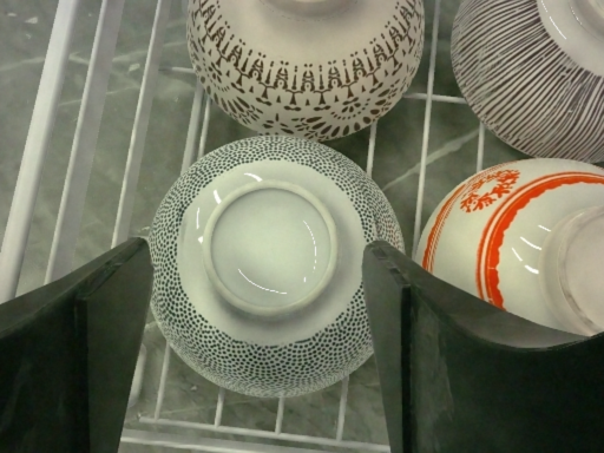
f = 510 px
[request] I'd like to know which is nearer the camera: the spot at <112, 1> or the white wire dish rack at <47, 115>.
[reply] the white wire dish rack at <47, 115>
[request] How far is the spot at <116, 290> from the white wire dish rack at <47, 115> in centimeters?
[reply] approximately 5.8 cm
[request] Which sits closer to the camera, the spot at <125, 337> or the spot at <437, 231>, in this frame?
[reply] the spot at <125, 337>
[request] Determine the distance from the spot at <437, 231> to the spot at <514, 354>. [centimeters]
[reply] approximately 16.2 cm
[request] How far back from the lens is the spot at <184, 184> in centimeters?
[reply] approximately 20.2 cm
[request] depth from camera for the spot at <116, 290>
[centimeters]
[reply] approximately 12.0 cm
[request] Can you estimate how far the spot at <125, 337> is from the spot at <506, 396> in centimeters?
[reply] approximately 9.3 cm
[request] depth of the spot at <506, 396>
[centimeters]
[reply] approximately 6.6 cm
